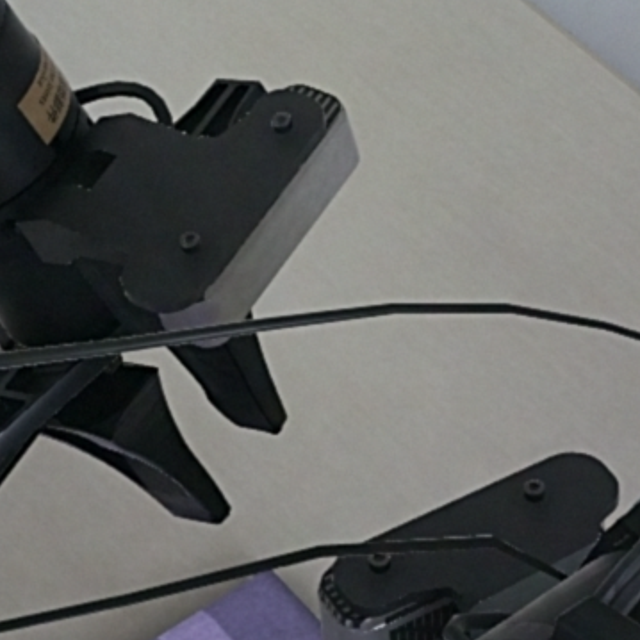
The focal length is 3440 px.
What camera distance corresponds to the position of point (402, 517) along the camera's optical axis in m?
1.16

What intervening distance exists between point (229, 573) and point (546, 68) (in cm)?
55.7

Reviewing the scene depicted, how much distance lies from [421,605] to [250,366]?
0.19 m

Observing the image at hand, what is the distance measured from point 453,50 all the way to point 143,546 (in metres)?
0.26

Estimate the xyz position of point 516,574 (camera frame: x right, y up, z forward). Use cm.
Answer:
(4.9, -6.3, 85.9)

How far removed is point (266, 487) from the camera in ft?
3.82

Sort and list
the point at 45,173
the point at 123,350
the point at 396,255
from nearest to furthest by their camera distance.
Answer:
the point at 123,350, the point at 45,173, the point at 396,255

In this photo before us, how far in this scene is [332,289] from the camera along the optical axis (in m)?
1.22

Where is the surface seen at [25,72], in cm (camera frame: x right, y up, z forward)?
(-8.1, 6.9, 95.0)

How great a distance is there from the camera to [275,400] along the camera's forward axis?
3.449ft

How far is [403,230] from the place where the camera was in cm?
123.9

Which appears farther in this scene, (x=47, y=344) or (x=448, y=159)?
(x=448, y=159)

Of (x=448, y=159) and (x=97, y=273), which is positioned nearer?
(x=97, y=273)

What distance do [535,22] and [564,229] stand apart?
0.345 feet

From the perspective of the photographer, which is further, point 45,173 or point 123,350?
point 45,173

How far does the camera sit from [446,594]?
0.86 meters

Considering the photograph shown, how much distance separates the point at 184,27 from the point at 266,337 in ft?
0.51

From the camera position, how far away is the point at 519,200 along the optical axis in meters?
1.25

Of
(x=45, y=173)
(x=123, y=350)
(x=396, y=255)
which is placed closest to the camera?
(x=123, y=350)

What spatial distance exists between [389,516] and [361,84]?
0.20 m

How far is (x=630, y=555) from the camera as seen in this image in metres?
0.68

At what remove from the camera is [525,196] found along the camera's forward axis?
4.099 feet

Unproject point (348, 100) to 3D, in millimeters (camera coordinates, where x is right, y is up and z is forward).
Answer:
(11, 82, 1280)
